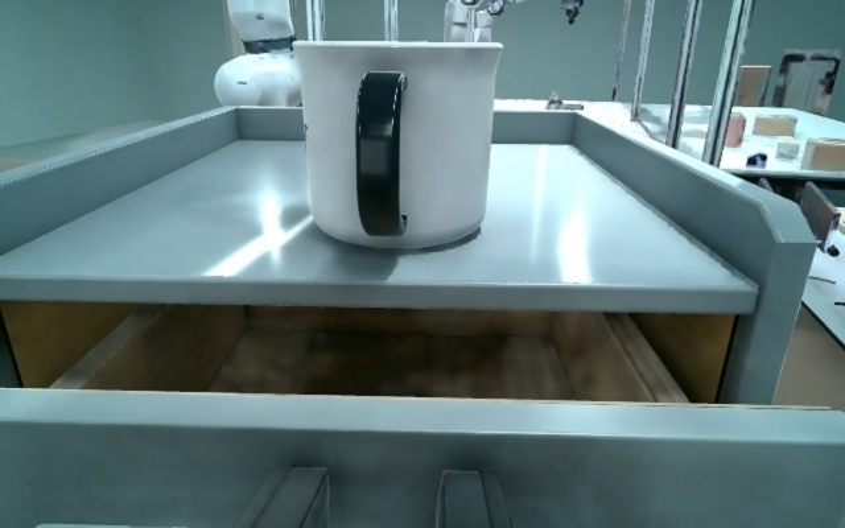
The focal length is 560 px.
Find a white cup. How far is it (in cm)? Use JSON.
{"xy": [379, 149], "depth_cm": 19.6}
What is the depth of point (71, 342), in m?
0.291
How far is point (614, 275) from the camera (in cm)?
22.9
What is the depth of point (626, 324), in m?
0.320
